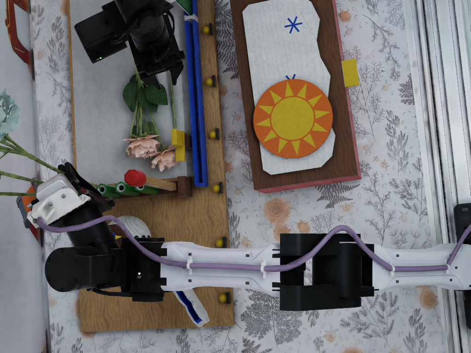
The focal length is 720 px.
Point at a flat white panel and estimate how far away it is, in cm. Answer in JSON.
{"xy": [273, 23], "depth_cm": 119.0}
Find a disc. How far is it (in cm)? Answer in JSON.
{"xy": [299, 108], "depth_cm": 116.2}
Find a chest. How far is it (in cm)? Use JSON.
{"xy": [340, 73], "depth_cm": 116.1}
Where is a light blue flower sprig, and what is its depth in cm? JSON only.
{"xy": [9, 119], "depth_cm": 83.3}
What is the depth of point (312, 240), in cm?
84.6
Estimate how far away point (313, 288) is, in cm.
84.3
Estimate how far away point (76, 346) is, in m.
1.32
